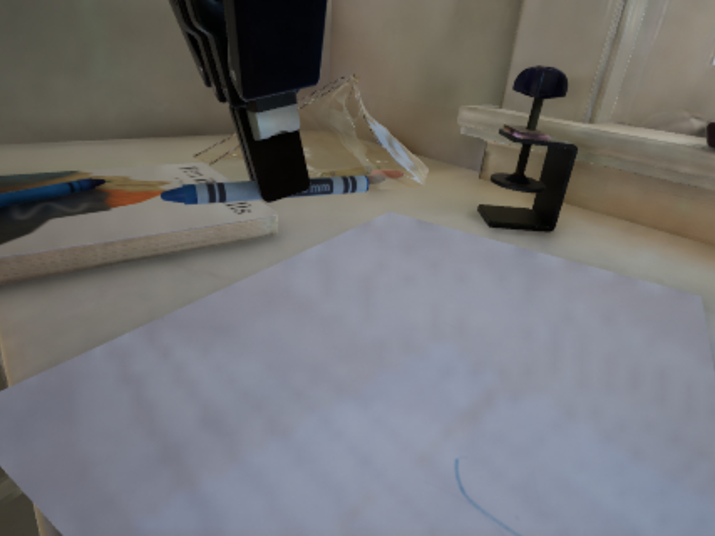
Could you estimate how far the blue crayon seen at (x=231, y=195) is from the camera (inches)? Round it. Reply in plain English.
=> About 7 inches.
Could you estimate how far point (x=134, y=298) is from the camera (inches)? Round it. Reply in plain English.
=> About 8 inches.
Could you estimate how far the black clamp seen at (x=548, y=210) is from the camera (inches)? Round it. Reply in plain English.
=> About 14 inches.
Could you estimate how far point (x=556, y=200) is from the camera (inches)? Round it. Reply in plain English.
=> About 13 inches.
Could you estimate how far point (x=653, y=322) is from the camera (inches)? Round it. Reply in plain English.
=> About 9 inches.
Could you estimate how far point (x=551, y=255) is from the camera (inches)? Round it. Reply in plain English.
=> About 12 inches.
